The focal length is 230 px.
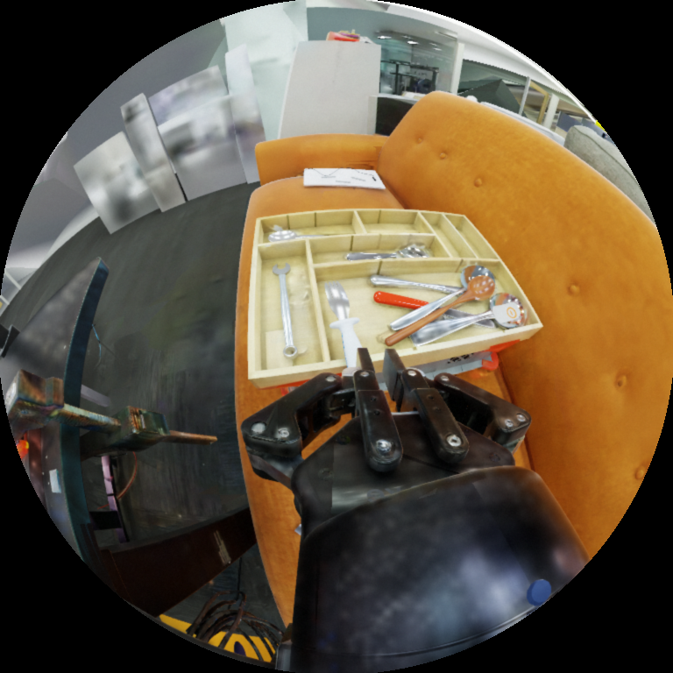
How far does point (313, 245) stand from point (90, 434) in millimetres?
370

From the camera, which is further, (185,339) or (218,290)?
(218,290)

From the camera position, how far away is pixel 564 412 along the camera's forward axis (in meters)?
0.249

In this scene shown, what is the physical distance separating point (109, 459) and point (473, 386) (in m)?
1.296

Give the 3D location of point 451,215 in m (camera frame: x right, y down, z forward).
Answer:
(0.250, -0.263, 0.416)

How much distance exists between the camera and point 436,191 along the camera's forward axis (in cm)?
53.0

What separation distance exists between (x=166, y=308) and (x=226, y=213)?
2.929 ft

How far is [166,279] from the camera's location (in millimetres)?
1141

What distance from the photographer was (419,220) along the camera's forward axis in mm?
408

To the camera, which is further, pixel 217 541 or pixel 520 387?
pixel 520 387

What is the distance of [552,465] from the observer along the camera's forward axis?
0.256 m

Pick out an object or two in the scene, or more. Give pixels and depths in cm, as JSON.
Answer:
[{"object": "white board", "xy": [369, 181], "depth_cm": 76.1}, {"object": "silver serving utensil", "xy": [470, 274], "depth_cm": 35.3}, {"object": "silver combination wrench", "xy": [284, 272], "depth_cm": 33.6}, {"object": "red handled utensil", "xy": [384, 298], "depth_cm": 31.3}]

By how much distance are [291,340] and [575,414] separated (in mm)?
475

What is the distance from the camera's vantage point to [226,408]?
0.788m

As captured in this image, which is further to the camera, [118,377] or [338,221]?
[118,377]

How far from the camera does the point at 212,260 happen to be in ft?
3.902

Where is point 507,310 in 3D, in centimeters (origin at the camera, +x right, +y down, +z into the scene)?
(29.6, -4.5, 32.6)

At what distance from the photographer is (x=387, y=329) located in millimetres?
301
